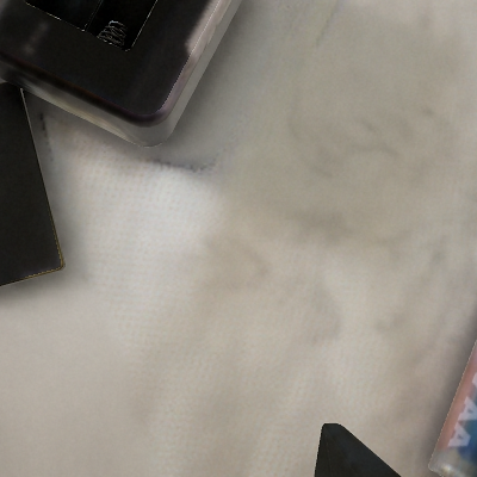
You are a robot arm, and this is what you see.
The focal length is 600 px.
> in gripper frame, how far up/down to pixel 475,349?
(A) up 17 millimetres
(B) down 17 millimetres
B
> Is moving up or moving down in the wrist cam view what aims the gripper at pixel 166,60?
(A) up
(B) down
A
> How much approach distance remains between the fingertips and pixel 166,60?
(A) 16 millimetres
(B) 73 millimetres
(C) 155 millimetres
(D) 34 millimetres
B
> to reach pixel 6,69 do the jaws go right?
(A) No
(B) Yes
A
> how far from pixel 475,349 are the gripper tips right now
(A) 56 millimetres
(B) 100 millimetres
B
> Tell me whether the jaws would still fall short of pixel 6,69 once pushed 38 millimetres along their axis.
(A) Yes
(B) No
A
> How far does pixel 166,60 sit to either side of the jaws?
right 1 millimetre
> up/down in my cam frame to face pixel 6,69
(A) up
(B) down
A
